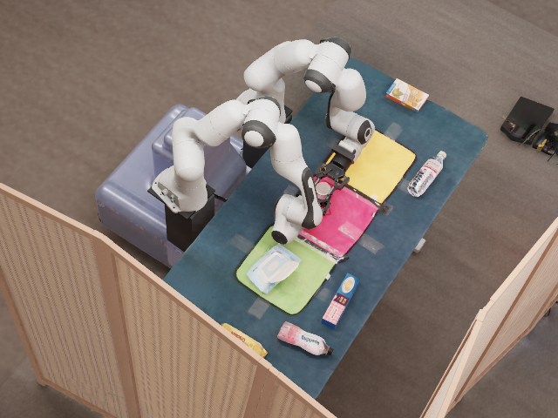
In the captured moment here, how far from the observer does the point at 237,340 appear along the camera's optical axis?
2.635 meters

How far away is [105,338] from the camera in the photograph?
11.319 ft

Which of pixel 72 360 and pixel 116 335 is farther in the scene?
pixel 72 360

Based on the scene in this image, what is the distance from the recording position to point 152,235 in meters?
4.363

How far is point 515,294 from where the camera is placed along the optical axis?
133.75 inches

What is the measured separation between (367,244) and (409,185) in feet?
0.991

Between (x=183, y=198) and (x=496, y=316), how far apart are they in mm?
1279

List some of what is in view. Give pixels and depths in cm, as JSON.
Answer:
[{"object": "green cloth", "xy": [291, 300], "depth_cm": 381.4}, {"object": "black case", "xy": [531, 121], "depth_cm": 512.4}, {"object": "light blue wipes pack", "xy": [271, 272], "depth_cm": 383.1}]

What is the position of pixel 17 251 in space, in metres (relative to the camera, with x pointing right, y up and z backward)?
(-0.813, -0.131, -3.196)

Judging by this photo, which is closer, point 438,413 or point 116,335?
point 438,413

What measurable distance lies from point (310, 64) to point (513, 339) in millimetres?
1571

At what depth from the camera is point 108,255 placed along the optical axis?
2811 millimetres

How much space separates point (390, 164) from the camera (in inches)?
163.11

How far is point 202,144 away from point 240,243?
17.12 inches

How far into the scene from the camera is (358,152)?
4.032m

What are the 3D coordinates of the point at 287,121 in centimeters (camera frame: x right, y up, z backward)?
(3.4, 36.1, -423.6)

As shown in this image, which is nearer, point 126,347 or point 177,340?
point 177,340

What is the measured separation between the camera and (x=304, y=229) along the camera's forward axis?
3968 millimetres
